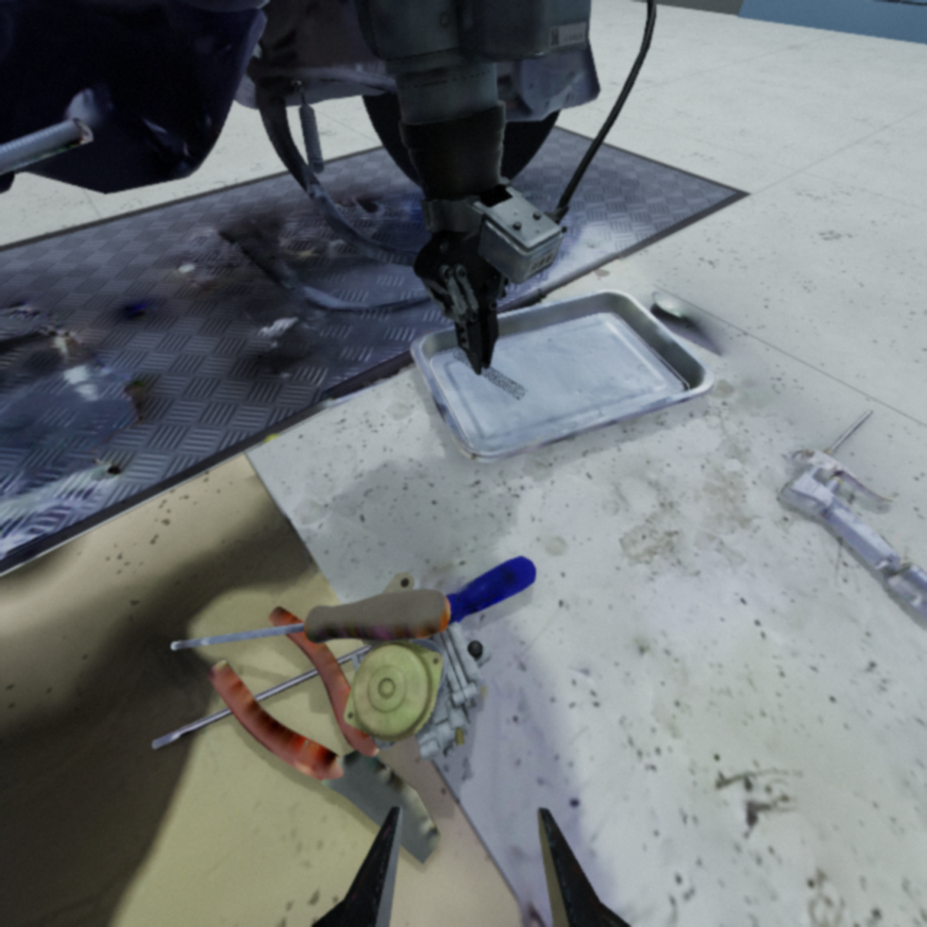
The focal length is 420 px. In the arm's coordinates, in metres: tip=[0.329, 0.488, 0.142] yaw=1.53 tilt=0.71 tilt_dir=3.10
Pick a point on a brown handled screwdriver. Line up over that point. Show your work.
Brown handled screwdriver: pixel (423, 616)
Going straight down, the gripper lands at: (467, 786)
Error right in the image ≈ -0.025 m
Error up in the image ≈ 0.079 m
Image right, in the arm's axes = (cos(yaw), sin(yaw)) = (cos(1.53), sin(1.53)) = (0.041, 0.999)
Image up, in the arm's axes = (-sin(yaw), cos(yaw)) = (-0.999, 0.041)
Move = error right × image right + error up × image up = -0.025 × (0.041, 0.999) + 0.079 × (-0.999, 0.041) = (-0.080, -0.022) m
New position = tip + move = (0.329, 0.488) + (-0.080, -0.022) = (0.249, 0.466) m
Distance to move = √((-0.080)² + (-0.022)²) = 0.083 m
Lined up to begin with (within 0.02 m)? 0.083 ≥ 0.02, so no
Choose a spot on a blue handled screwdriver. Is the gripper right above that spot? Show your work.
Blue handled screwdriver: pixel (523, 569)
Going straight down, the gripper lands at: (467, 786)
Error right in the image ≈ 0.045 m
Error up in the image ≈ 0.137 m
Image right, in the arm's axes = (cos(yaw), sin(yaw)) = (cos(1.53), sin(1.53)) = (0.041, 0.999)
Image up, in the arm's axes = (-sin(yaw), cos(yaw)) = (-0.999, 0.041)
Move = error right × image right + error up × image up = 0.045 × (0.041, 0.999) + 0.137 × (-0.999, 0.041) = (-0.135, 0.051) m
New position = tip + move = (0.329, 0.488) + (-0.135, 0.051) = (0.194, 0.539) m
Distance to move = √((-0.135)² + 0.051²) = 0.144 m
Lined up (within 0.02 m)? 0.144 ≥ 0.02, so no
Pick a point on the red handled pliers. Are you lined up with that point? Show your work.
Red handled pliers: pixel (372, 778)
Going straight down, the gripper lands at: (467, 786)
Error right in the image ≈ -0.060 m
Error up in the image ≈ 0.005 m
Image right, in the arm's axes = (cos(yaw), sin(yaw)) = (cos(1.53), sin(1.53)) = (0.041, 0.999)
Image up, in the arm's axes = (-sin(yaw), cos(yaw)) = (-0.999, 0.041)
Move = error right × image right + error up × image up = -0.060 × (0.041, 0.999) + 0.005 × (-0.999, 0.041) = (-0.007, -0.060) m
New position = tip + move = (0.329, 0.488) + (-0.007, -0.060) = (0.322, 0.428) m
Distance to move = √((-0.007)² + (-0.060)²) = 0.060 m
Lined up (within 0.02 m)? 0.060 ≥ 0.02, so no
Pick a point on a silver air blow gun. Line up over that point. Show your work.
Silver air blow gun: pixel (824, 496)
Going straight down, the gripper lands at: (467, 786)
Error right in the image ≈ 0.329 m
Error up in the image ≈ 0.211 m
Image right, in the arm's axes = (cos(yaw), sin(yaw)) = (cos(1.53), sin(1.53)) = (0.041, 0.999)
Image up, in the arm's axes = (-sin(yaw), cos(yaw)) = (-0.999, 0.041)
Move = error right × image right + error up × image up = 0.329 × (0.041, 0.999) + 0.211 × (-0.999, 0.041) = (-0.197, 0.337) m
New position = tip + move = (0.329, 0.488) + (-0.197, 0.337) = (0.132, 0.825) m
Distance to move = √((-0.197)² + 0.337²) = 0.390 m
Lined up to begin with (within 0.02 m)? 0.390 ≥ 0.02, so no
